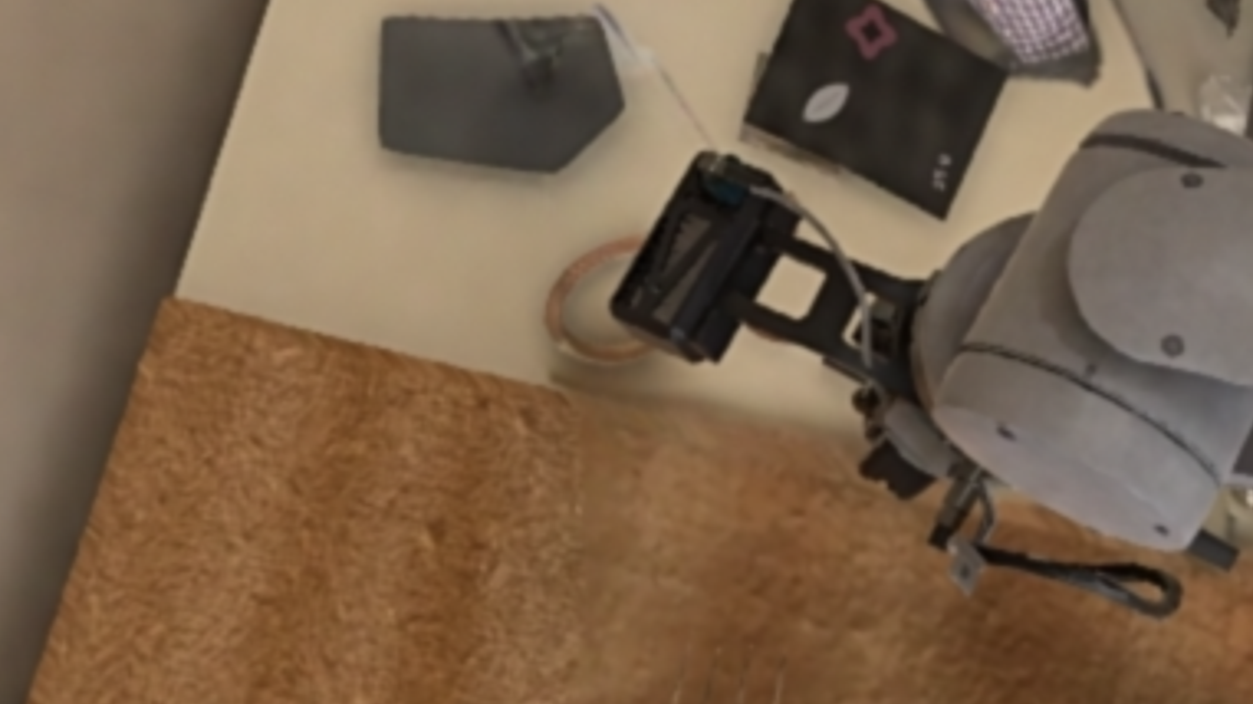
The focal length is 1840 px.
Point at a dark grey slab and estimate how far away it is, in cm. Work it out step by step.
Position in the image: (465, 74)
Edges: (378, 93), (620, 93)
Size in the image = 620 − 378 = 242 px
Actual size ≈ 10.8 cm
Distance = focal length × actual size / size in the image = 1840 × 10.8 / 242 = 82.1 cm
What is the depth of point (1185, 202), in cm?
44.9
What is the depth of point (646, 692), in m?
0.719
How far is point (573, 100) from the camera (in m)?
0.795
